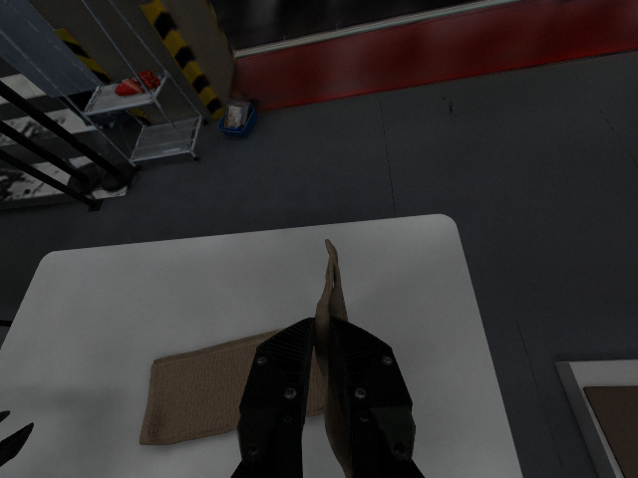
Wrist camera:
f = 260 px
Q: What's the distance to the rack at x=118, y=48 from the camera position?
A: As far as I can tell, the rack at x=118, y=48 is 1368 millimeters from the camera.
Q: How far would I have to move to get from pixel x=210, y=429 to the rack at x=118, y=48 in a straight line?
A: A straight line from pixel x=210, y=429 to the rack at x=118, y=48 would be 1840 millimeters long.
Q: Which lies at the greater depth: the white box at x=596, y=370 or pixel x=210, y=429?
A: Comparing the white box at x=596, y=370 with pixel x=210, y=429, the object at greater depth is the white box at x=596, y=370.
